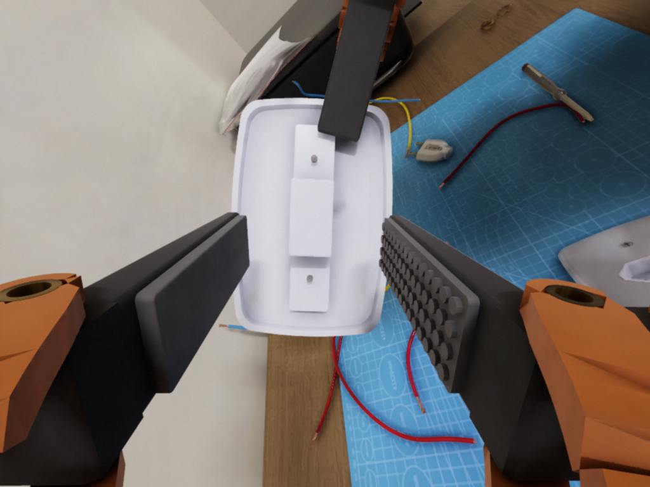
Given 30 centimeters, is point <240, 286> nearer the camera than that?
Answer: Yes
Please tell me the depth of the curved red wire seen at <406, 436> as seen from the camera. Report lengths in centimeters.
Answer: 26.0 centimeters
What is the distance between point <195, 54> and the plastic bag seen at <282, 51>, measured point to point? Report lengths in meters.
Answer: 0.284 meters
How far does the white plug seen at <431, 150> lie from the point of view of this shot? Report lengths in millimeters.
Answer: 398 millimeters
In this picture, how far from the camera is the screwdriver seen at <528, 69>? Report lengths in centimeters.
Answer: 36.6 centimeters
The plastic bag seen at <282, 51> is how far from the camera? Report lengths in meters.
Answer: 0.544 meters
